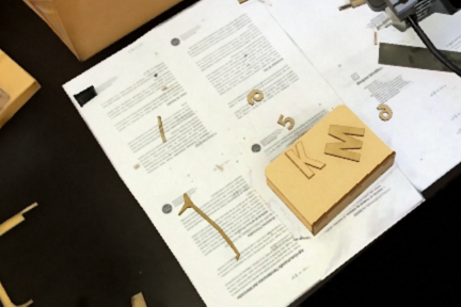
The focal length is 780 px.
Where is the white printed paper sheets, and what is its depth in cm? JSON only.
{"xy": [220, 57], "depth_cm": 77.4}
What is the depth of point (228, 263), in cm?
68.5
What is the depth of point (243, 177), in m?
0.719
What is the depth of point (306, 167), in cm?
69.3
